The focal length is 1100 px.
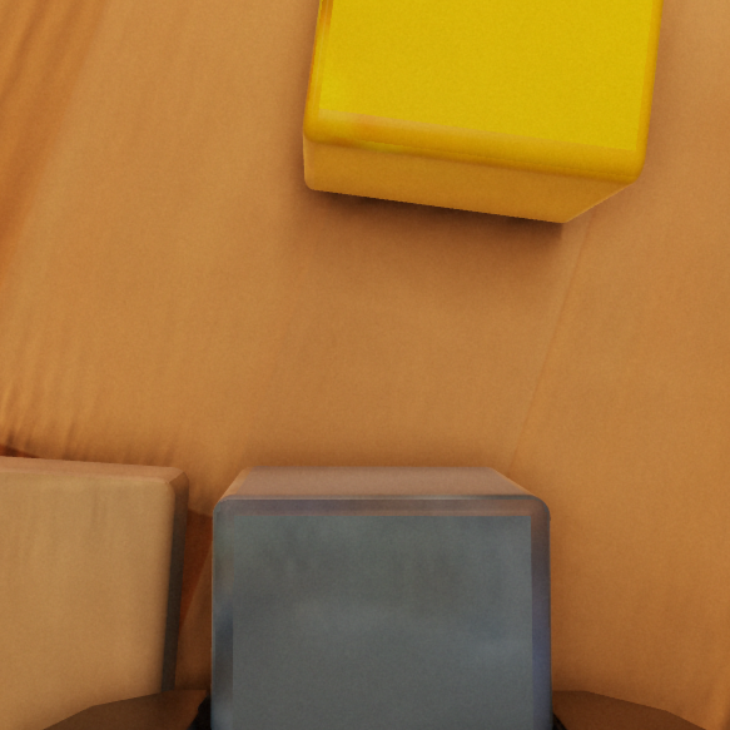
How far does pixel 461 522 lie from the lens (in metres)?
0.095

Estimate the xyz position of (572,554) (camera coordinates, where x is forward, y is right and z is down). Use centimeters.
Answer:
(12.5, 2.3, 2.1)

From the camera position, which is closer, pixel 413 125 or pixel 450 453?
pixel 413 125

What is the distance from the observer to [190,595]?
0.404 feet

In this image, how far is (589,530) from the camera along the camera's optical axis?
0.411ft

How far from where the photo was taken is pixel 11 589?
10.6cm

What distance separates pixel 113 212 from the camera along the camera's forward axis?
0.404ft

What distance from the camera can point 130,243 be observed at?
0.123m

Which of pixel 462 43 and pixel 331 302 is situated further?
pixel 331 302

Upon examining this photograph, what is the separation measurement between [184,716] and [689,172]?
8.0 cm

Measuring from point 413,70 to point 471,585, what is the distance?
44 millimetres

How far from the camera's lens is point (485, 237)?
125 millimetres

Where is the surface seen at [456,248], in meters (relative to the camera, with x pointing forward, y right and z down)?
(0.125, 0.010, -0.013)

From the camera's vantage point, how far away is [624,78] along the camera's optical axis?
0.095 meters

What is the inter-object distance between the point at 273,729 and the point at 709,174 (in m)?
0.077
